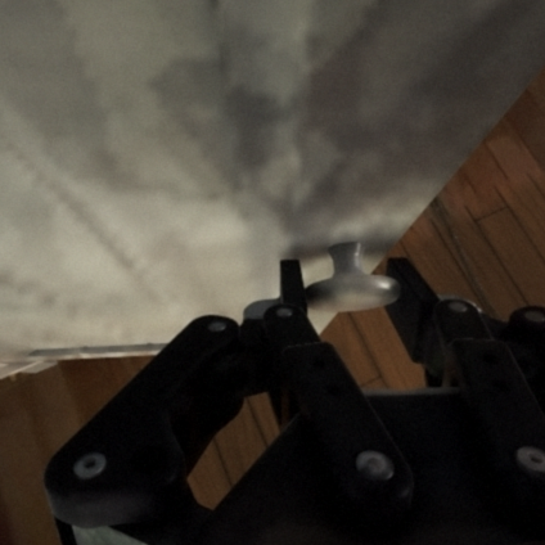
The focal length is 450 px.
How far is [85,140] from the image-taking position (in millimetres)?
101

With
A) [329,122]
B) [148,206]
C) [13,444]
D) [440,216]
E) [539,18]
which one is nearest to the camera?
[539,18]

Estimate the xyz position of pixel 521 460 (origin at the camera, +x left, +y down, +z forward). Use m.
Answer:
(-0.039, 0.030, 0.072)

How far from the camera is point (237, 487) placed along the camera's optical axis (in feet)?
0.255

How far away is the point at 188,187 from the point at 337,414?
0.075 m

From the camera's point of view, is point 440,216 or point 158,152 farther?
point 440,216

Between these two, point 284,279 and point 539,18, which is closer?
point 539,18

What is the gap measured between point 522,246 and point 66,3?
0.697 m

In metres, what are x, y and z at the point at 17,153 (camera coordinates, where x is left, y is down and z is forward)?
(0.060, -0.028, 0.105)

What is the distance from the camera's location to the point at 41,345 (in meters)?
0.438

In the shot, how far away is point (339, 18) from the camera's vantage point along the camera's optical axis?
0.201ft

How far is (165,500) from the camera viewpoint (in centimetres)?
7.6

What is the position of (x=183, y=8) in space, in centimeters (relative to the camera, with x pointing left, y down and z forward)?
(1.4, -4.0, 6.7)

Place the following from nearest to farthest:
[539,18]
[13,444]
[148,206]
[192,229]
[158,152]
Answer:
[539,18] → [158,152] → [148,206] → [192,229] → [13,444]

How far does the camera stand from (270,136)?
0.095 meters

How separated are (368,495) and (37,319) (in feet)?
0.971

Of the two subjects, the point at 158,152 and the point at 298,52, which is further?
the point at 158,152

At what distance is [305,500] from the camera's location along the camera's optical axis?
0.243ft

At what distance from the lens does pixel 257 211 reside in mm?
138

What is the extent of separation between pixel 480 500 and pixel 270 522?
34 mm

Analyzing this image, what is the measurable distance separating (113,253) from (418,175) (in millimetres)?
123

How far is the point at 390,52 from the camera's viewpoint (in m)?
0.068

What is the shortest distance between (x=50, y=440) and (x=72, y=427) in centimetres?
3.0
